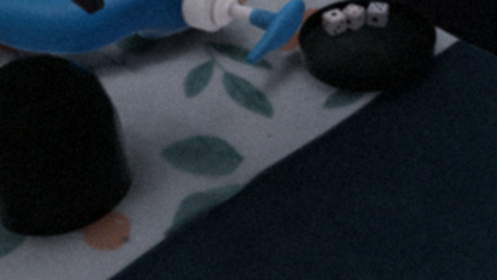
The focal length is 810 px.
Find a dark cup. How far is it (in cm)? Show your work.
Position in the image: (44, 167)
Edges: (18, 58), (75, 230)
Size in the image = sqrt((75 - 18)**2 + (230 - 58)**2) = 181 px
Physical size ~ 9.0 cm
Distance = focal length * physical size / size in the image = 810 * 9.0 / 181 = 40.3 cm
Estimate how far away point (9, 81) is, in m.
0.39
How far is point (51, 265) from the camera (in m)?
0.39
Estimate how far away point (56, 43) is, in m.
0.49
